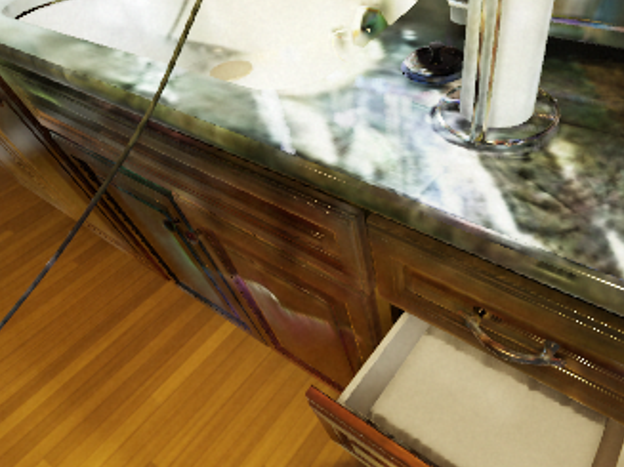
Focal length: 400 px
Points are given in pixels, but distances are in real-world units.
- Based on this photo, what's the distance between pixel (145,140) and pixel (426,384)? Reply in plain English.
- Around 557 mm, point to point.
- Tell me: pixel (350,246) or pixel (109,115), which is nearer the camera? Reply in plain English.
- Pretty sure it's pixel (350,246).
- I want to know how far pixel (426,384) is from the camera. Reply in plain English.
- That's 545 mm.
- Pixel (407,429) nearer to the lens than pixel (145,140)?
- yes
- Quick check: how far is pixel (109,115) from pixel (140,216)? Reply in plain English.
- The distance is about 385 mm.
